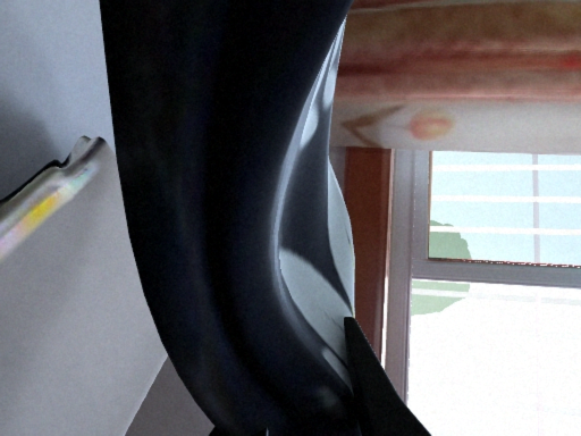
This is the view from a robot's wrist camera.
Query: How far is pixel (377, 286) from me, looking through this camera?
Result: 108.1 cm.
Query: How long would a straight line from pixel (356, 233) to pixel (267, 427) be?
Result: 104.0 cm.
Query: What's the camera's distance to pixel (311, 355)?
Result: 9.1 cm.
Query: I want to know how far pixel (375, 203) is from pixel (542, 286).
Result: 41.1 cm.
